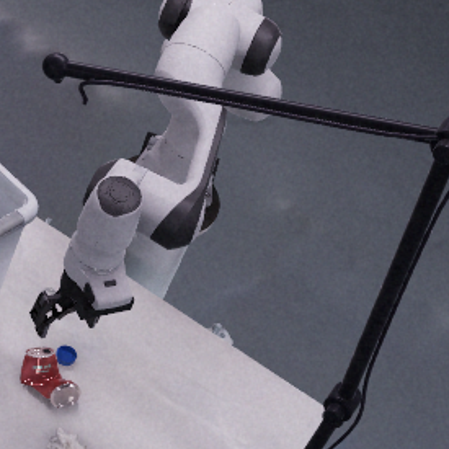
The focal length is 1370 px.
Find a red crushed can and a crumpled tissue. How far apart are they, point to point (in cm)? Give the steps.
Red crushed can: at (40, 376), depth ≈ 248.8 cm
Crumpled tissue: at (62, 446), depth ≈ 241.3 cm
Offset across the image ≈ 12.1 cm
Depth offset = 248.8 - 241.3 = 7.5 cm
Total distance = √(offset across the image² + depth offset²) = √(12.1² + 7.5²) = 14.2 cm
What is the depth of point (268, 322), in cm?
378.8
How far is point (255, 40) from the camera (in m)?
2.32
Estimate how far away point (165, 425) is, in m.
2.51
